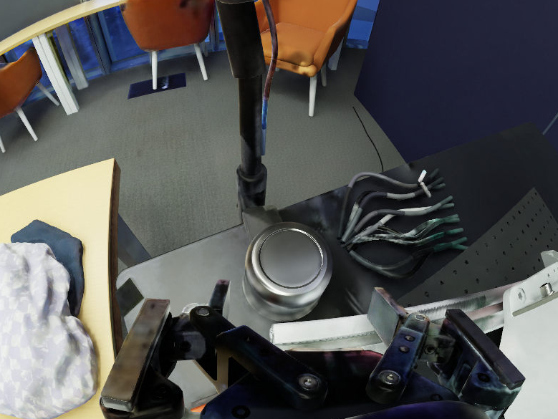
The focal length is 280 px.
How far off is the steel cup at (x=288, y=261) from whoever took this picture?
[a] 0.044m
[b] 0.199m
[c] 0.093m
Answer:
[b] 0.199m
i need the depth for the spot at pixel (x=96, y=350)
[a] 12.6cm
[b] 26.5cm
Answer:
[b] 26.5cm
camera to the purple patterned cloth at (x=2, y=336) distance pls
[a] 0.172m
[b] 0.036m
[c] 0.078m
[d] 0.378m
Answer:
[a] 0.172m
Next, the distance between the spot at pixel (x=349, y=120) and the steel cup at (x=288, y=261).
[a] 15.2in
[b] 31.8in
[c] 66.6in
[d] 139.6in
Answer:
[c] 66.6in
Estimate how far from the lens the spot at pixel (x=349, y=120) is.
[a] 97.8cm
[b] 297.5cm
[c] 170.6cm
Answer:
[c] 170.6cm
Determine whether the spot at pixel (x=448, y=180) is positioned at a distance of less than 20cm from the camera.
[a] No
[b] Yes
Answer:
[a] No
